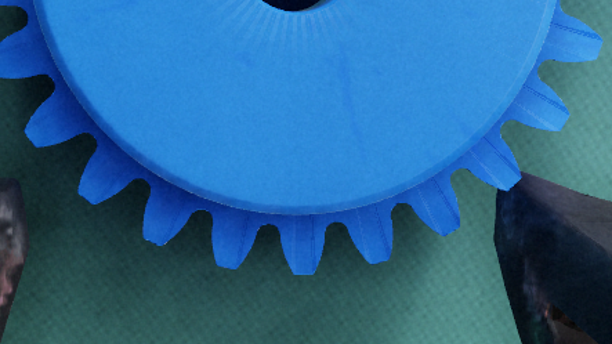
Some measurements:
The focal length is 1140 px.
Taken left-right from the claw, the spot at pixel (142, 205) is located 1.8cm left.
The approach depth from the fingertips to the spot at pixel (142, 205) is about 1.1cm.
